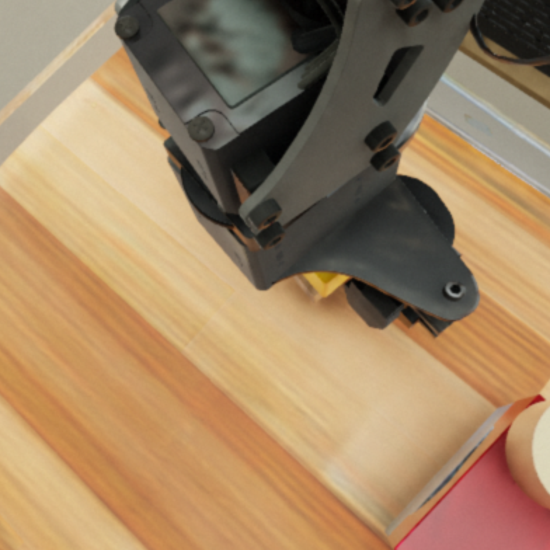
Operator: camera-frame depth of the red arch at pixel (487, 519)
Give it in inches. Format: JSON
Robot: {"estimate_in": 8}
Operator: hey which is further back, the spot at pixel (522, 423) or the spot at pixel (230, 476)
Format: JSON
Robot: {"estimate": "spot at pixel (230, 476)"}
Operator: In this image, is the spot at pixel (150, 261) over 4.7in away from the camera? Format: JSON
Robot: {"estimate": true}
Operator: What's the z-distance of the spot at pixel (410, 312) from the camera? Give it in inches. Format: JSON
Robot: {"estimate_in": 8}
